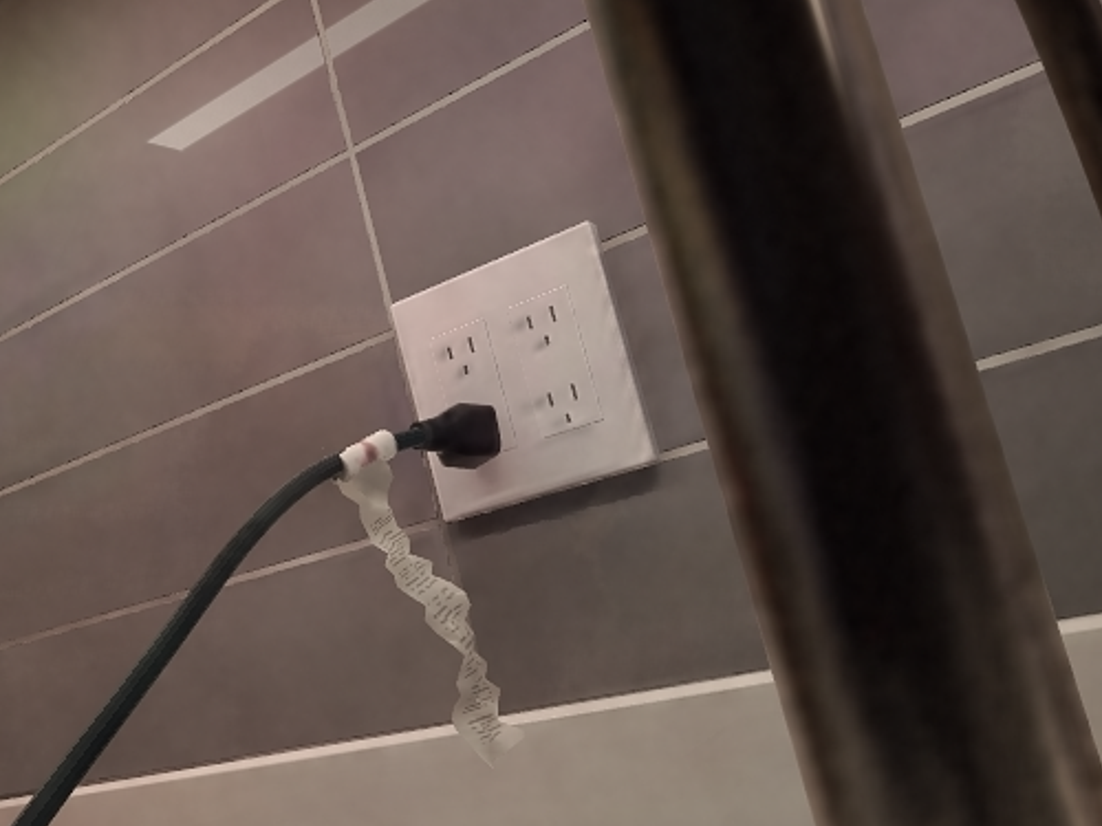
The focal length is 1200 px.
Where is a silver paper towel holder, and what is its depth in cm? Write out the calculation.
Position in the image: (752, 98)
Opposite edges: (716, 474), (986, 398)
Size in the image = sqrt((986 - 716)**2 + (474 - 398)**2) = 280 px
Physical size ~ 2.4 cm
Distance from the camera = focal length * physical size / size in the image = 1200 * 2.4 / 280 = 10.3 cm
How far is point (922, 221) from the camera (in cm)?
10.7
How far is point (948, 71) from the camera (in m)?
0.474
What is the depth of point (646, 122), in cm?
11.2
